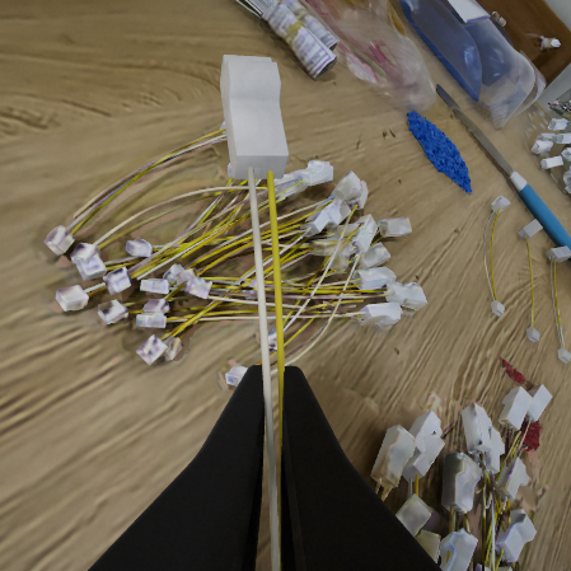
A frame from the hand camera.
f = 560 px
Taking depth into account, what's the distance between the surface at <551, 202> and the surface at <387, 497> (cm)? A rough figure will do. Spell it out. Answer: Forty-four centimetres.
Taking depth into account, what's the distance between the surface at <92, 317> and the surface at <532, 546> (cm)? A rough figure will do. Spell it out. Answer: Twenty-three centimetres.
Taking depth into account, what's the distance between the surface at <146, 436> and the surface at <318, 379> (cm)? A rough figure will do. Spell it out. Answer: Nine centimetres.
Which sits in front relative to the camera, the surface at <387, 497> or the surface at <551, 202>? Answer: The surface at <387, 497>.
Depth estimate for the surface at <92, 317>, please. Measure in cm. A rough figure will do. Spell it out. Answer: Twenty centimetres.
